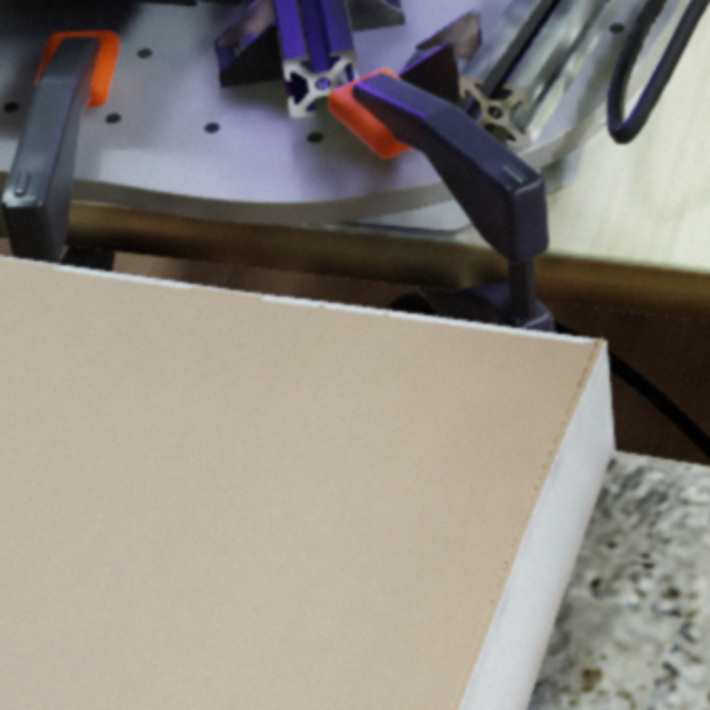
Between the spot at pixel <353, 207> and the spot at pixel <272, 462>, which is nearer the lens?
The spot at pixel <272, 462>
Please tell me the depth of the spot at pixel <51, 136> as seen from the camera. Report lengths in cm. A rough figure will do. Write numbers in words.
Ninety-one centimetres
How far back from the lens is the spot at pixel <301, 443>, in cm? A rough figure will do. Write numbers in words.
Sixty-seven centimetres
Would you say the spot at pixel <349, 437> sits under 140 centimetres away from the camera? Reply YES or NO.
YES
Give the depth of the spot at pixel <481, 245> relative to the camera. Report lengths in cm. A rough figure will do. Write numbers in words.
Ninety-one centimetres
